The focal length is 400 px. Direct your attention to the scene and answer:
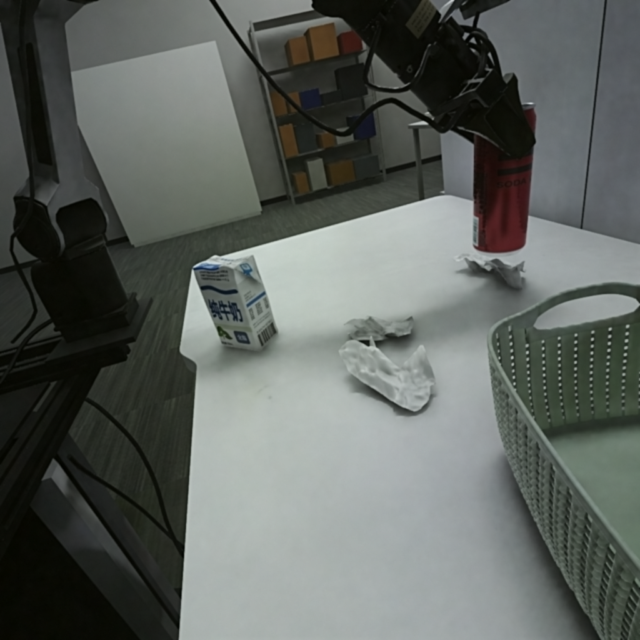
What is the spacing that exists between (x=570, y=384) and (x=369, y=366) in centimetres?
15.5

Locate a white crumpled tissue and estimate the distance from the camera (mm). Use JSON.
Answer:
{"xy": [362, 360], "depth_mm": 366}

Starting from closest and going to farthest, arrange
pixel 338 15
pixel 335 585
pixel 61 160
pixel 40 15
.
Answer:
1. pixel 335 585
2. pixel 338 15
3. pixel 40 15
4. pixel 61 160

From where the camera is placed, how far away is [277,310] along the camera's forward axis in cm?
56.4

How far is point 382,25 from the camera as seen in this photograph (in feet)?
1.089

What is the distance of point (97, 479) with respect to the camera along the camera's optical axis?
43.5 centimetres

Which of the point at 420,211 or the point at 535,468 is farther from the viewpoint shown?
the point at 420,211

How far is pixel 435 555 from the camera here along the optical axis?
0.748ft

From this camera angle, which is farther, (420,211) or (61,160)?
(420,211)

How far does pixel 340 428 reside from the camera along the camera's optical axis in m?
0.334

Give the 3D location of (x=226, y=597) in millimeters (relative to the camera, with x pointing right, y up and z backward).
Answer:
(-54, -161, -232)

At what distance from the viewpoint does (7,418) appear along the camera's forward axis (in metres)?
0.473

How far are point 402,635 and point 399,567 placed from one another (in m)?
0.033

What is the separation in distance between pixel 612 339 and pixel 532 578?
0.156 metres

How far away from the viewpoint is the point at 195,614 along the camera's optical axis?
8.96 inches

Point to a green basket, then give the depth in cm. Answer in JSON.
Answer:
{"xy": [576, 526], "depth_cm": 15.5}

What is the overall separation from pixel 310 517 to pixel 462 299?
12.61 inches

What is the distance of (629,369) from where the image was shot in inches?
10.57

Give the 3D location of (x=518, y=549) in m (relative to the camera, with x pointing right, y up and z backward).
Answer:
(0.110, -0.127, -0.222)

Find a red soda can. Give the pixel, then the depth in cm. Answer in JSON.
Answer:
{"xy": [500, 185], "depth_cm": 40.5}
